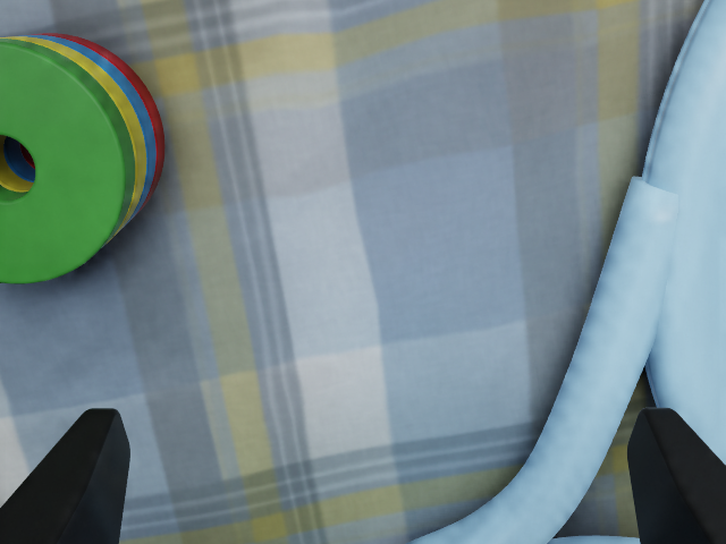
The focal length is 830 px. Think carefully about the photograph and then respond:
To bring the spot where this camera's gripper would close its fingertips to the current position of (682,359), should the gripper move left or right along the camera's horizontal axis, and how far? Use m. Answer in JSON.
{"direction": "right", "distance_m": 0.065}

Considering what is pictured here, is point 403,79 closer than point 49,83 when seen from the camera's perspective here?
No

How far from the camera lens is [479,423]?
0.655 ft

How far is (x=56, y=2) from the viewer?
169 mm

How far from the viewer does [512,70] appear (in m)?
0.173

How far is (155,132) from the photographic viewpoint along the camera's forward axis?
170 mm

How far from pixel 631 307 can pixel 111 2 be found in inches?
4.86

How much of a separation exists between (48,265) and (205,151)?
4.3 cm

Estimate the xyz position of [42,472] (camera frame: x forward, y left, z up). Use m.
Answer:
(0.099, 0.038, -0.024)

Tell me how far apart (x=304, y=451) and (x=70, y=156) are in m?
0.093

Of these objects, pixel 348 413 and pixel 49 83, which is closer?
pixel 49 83

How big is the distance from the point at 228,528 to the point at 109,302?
66mm

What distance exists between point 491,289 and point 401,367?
0.028 metres

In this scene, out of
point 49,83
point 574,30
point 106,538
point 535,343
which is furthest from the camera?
point 535,343

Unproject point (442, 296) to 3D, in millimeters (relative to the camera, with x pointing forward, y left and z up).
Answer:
(189, -18, -6)

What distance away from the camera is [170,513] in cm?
20.8

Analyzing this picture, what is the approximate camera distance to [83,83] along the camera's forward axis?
142 mm

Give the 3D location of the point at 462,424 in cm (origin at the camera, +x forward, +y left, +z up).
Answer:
(20.0, -2.4, -3.7)

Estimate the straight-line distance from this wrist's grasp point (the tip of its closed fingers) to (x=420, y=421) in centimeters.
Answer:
8.8

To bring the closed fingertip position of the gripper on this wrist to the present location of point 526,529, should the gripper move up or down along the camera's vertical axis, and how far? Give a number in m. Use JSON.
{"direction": "down", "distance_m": 0.036}

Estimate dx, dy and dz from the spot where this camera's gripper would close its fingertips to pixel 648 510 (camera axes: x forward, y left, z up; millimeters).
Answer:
(-7, -35, -9)

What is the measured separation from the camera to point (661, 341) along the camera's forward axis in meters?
0.173

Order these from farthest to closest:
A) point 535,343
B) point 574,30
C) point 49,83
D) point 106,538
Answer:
point 535,343 > point 574,30 > point 49,83 > point 106,538

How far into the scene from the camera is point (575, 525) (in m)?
0.209

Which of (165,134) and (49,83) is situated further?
(165,134)

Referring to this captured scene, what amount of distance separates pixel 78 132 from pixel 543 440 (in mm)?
118

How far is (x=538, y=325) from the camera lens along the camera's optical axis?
19.1 cm
